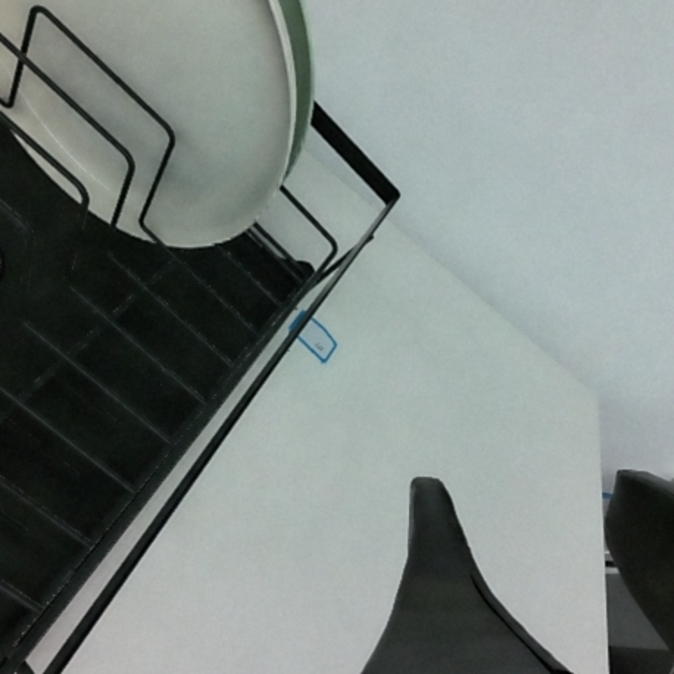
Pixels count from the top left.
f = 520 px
Between the point at x=33, y=484 and the point at x=545, y=350, which is further from where the shot was taken?

the point at x=545, y=350

Tell me if the black dish rack seen at x=24, y=670 is nearer to the camera than 7 cm.

no

Which has more distance from the camera: the point at x=448, y=174 or the point at x=434, y=523?

the point at x=448, y=174

Depth of the point at x=215, y=253 from the viewer?

around 35 cm

Who's closer to the camera, the point at x=242, y=171 or the point at x=570, y=245?

the point at x=242, y=171

